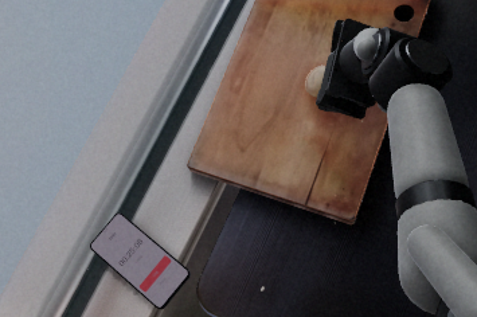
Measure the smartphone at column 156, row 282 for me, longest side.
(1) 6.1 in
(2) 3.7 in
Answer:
1
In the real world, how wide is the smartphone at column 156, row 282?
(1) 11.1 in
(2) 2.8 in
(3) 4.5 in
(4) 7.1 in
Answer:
2
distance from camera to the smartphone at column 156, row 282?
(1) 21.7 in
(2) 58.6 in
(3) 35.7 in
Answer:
3
